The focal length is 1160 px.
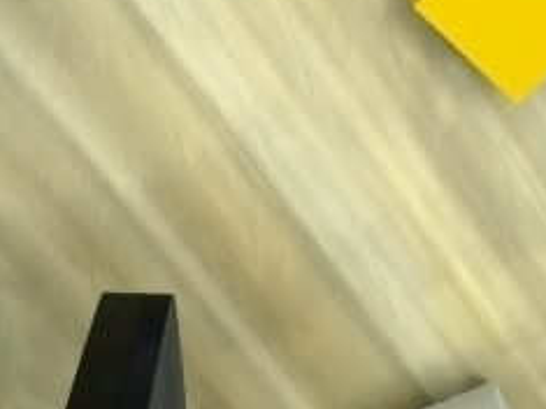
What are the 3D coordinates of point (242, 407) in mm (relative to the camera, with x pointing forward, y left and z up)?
(316, 8, -54)

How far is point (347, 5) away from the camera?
0.264 m

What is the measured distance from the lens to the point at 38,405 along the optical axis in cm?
32.0

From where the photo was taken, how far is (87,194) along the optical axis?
290mm

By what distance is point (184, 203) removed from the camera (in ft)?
0.950

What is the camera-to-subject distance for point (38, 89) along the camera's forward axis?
27.8 centimetres

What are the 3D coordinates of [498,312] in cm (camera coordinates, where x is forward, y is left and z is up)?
(29.8, -5.8, -2.8)

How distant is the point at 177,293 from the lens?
301mm

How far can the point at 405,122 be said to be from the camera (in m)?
0.276

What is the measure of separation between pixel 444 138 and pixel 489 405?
0.070m

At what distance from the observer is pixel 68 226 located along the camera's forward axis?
0.294 meters

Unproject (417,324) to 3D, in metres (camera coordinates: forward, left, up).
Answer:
(0.301, -0.038, -0.031)

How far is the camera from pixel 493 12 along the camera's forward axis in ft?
0.779
